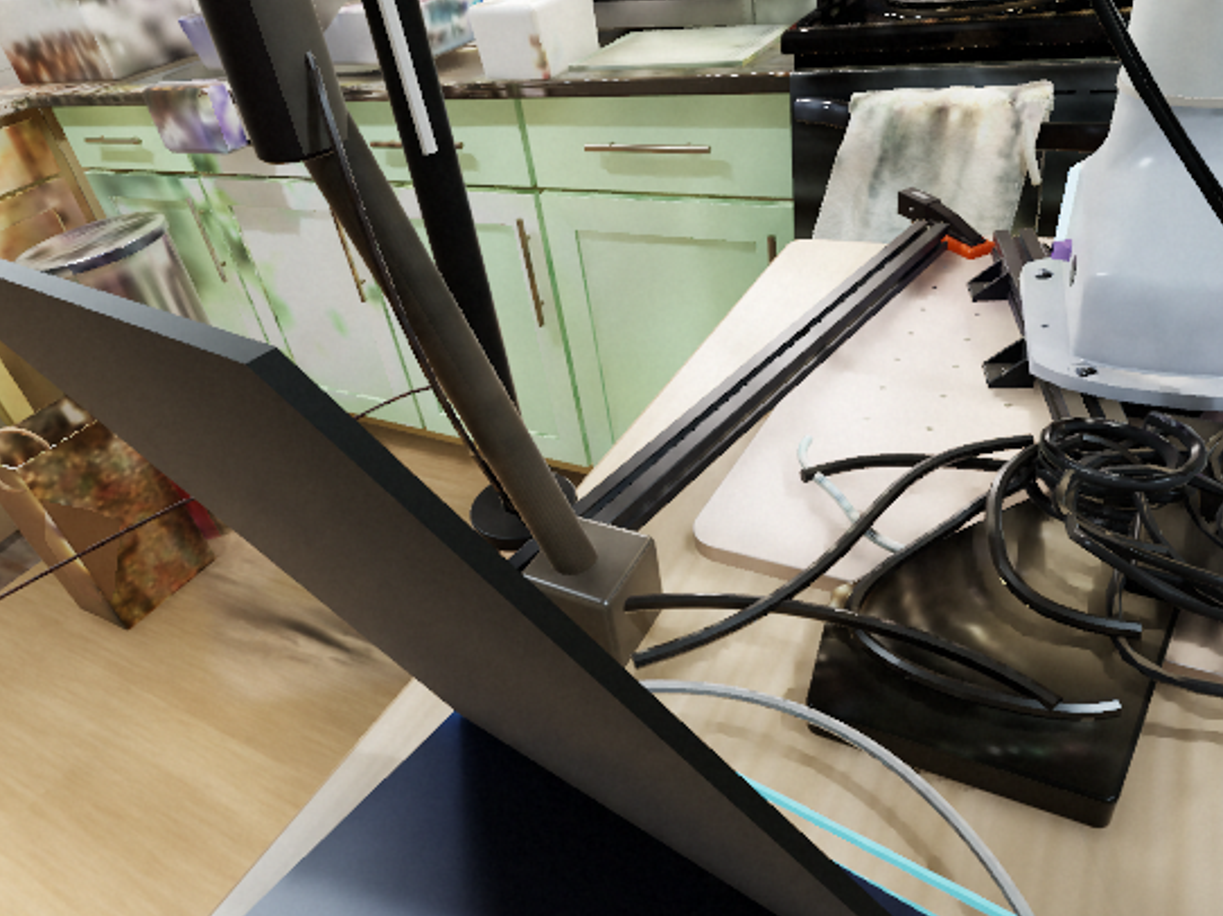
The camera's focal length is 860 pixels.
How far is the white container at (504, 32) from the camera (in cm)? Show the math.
True span ~ 18.4 cm
Edges: (476, 39), (595, 22)
Span in pixels = sqrt((595 - 476)**2 + (39 - 22)**2) = 120 px
Depth = focal length * true span / span in pixels = 860 * 18.4 / 120 = 131.9 cm
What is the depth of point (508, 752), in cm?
33.6
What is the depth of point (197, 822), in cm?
131.6
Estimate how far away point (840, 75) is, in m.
0.961
